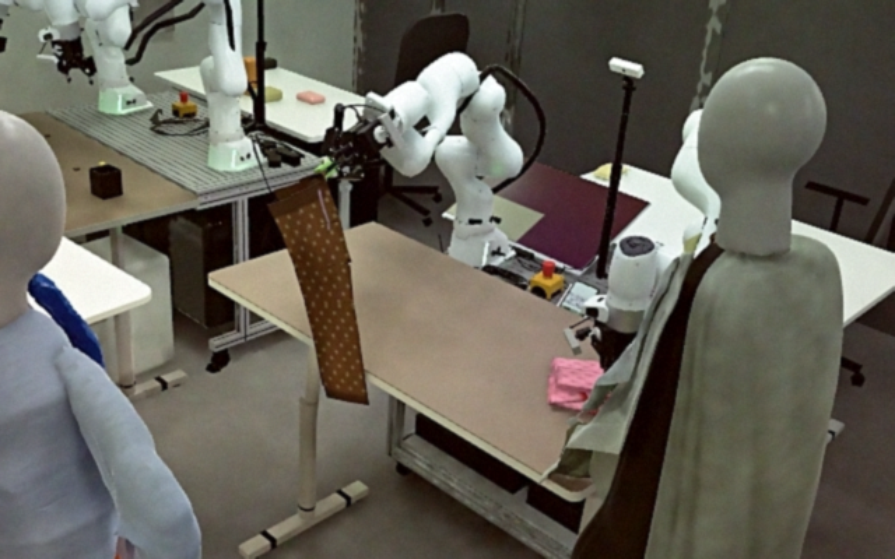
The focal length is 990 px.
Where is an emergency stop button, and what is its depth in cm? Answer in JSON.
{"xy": [544, 278], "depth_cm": 286.8}
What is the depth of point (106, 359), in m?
3.587
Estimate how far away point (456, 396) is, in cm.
212.4
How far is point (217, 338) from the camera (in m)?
3.777
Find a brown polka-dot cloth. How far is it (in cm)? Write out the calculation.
Pixel: (337, 362)
Edge pixels: (295, 183), (361, 403)
Size in pixels = sqrt((361 - 295)^2 + (403 - 183)^2) = 230 px
Actual size ≈ 52.0 cm
Distance = focal length * actual size / size in pixels = 990 * 52.0 / 230 = 223.8 cm
